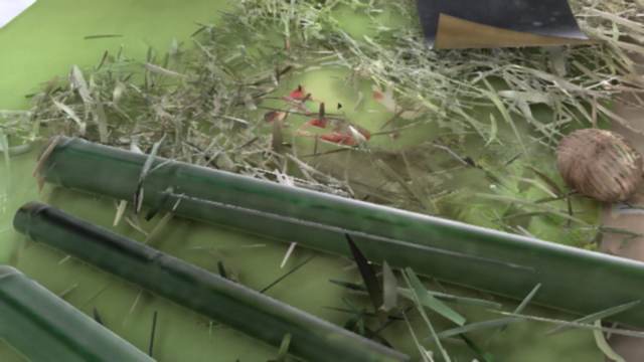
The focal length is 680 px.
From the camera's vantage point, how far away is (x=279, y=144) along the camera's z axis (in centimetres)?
45.1

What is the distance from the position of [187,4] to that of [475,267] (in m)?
0.39

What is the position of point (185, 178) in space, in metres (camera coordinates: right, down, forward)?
(-0.080, -0.001, 0.396)

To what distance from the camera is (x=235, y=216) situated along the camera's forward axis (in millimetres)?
387

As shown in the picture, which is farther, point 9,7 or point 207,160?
point 9,7

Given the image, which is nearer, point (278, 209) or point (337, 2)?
point (278, 209)

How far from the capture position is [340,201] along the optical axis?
375 millimetres

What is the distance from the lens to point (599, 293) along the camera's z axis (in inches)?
12.95

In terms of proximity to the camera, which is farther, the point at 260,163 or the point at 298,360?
the point at 260,163

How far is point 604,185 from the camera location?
39.1 cm

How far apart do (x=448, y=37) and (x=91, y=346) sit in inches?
12.39

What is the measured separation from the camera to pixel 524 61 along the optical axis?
51.7 cm

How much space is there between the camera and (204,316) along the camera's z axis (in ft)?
1.16

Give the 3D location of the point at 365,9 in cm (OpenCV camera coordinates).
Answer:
(3.8, -15.0, 59.1)

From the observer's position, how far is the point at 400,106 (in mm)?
487

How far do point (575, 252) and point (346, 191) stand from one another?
144 mm

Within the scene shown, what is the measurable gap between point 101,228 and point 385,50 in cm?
27.0
